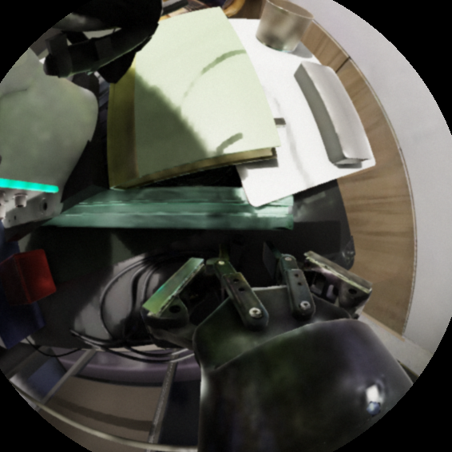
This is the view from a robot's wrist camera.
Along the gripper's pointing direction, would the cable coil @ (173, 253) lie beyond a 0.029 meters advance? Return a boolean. False
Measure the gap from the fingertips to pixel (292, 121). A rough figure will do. 0.14 meters.
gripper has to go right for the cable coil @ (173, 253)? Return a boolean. False
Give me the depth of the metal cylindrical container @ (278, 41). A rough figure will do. 0.13 meters.
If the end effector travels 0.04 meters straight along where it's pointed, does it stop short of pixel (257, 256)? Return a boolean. False
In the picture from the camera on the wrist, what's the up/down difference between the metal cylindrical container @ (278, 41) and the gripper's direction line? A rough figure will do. 0.26 meters up.
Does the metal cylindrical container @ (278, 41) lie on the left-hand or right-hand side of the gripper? Right.
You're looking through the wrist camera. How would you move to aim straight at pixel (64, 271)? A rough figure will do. 0.25 meters left; 0.05 meters down.
